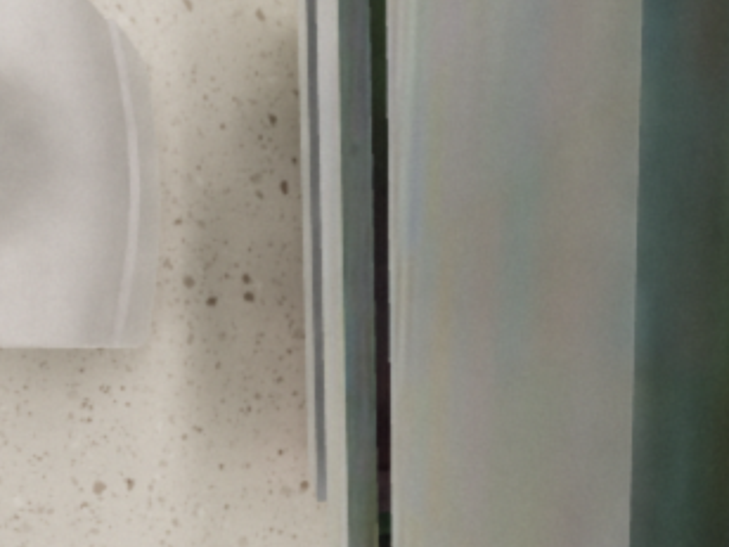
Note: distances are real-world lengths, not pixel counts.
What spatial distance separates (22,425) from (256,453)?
32.3cm

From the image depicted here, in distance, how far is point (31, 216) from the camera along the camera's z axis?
490 millimetres

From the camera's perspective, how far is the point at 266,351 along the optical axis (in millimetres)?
803

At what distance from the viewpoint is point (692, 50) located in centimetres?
7.9

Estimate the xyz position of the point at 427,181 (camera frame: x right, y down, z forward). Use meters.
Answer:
(0.019, -0.025, 0.174)

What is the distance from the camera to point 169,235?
0.794 m

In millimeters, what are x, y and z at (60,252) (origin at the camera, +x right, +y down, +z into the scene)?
(-286, -12, 521)

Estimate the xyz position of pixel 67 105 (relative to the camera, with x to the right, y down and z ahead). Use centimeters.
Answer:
(-27.4, -14.4, 53.2)

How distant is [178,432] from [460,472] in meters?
0.723

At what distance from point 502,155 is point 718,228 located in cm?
4.9

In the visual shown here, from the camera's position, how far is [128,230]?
63.2cm

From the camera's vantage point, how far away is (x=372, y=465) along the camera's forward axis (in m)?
0.350

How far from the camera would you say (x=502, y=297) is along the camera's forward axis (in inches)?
4.59

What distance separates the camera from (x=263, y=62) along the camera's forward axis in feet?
2.753

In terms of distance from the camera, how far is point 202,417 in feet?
2.554
